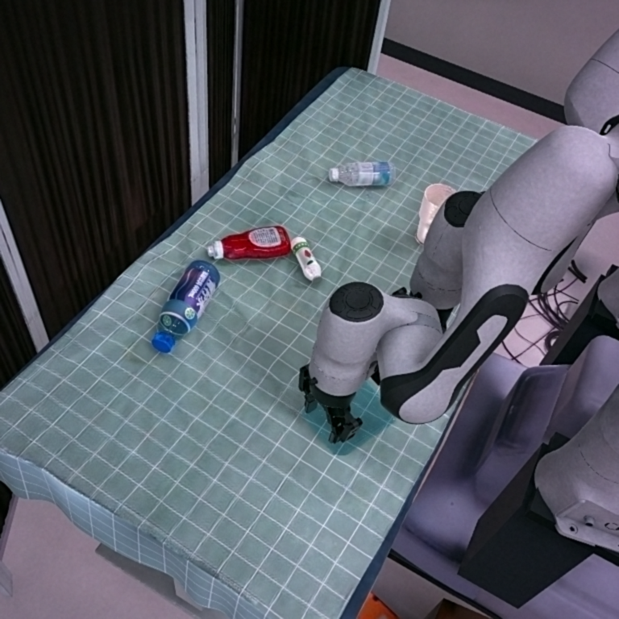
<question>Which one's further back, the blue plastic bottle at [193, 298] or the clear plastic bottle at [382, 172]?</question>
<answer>Farther: the clear plastic bottle</answer>
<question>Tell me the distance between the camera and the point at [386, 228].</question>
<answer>It's roughly 1.50m from the lens.</answer>
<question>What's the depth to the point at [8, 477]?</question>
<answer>Looks like 1.13m.</answer>
